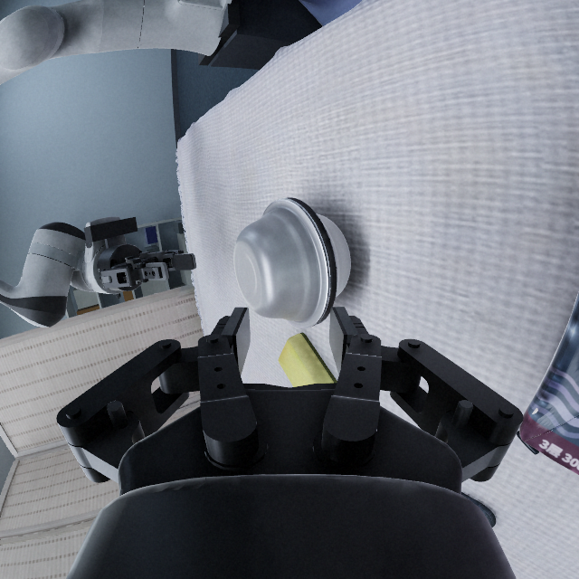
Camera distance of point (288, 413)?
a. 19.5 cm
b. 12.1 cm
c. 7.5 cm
c.
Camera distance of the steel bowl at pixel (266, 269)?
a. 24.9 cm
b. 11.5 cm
a.
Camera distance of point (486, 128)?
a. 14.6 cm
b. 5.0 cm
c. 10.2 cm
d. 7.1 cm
a.
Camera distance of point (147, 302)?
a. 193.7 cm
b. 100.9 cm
b.
